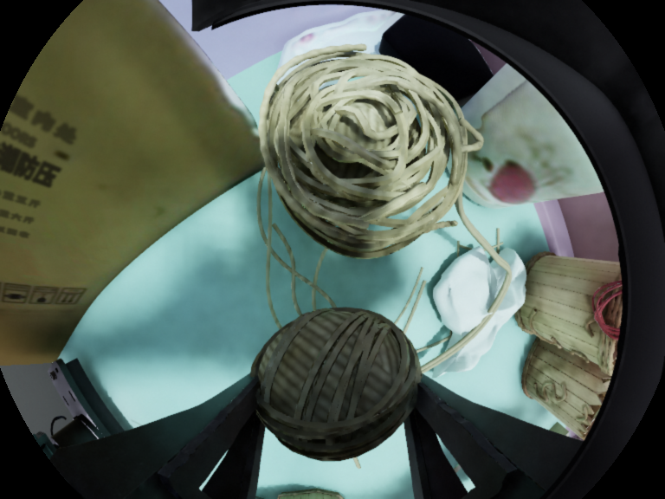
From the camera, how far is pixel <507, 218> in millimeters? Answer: 161
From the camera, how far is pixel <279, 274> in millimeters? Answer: 163
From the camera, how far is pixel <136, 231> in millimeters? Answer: 135
